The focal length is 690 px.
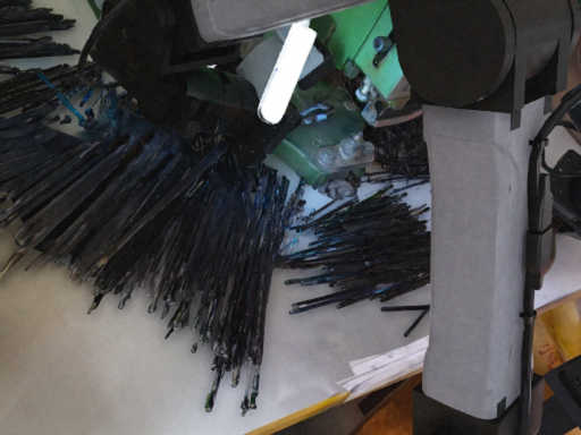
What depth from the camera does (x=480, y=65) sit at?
339 mm

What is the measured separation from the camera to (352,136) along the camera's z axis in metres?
0.72

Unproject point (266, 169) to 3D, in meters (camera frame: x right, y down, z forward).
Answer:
(-0.024, -0.048, 0.686)

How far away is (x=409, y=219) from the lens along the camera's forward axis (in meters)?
0.74

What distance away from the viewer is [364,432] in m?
1.32

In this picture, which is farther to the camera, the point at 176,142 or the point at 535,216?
the point at 176,142

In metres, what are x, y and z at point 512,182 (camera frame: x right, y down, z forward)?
(0.122, -0.019, 0.379)

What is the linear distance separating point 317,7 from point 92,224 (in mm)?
269

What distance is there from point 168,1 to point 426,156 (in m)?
0.44

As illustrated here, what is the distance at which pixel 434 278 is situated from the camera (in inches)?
16.86

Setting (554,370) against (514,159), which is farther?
(554,370)

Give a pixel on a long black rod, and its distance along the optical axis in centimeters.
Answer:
(182, 186), 62.1 centimeters

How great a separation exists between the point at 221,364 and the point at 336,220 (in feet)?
0.70

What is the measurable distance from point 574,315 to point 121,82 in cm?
79.2

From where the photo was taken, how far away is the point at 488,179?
37.7cm

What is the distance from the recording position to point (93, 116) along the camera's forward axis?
2.084 feet

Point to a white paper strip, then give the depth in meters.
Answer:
(393, 368), 0.623 meters

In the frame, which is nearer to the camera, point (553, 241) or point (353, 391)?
point (353, 391)

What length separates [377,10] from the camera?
0.60m
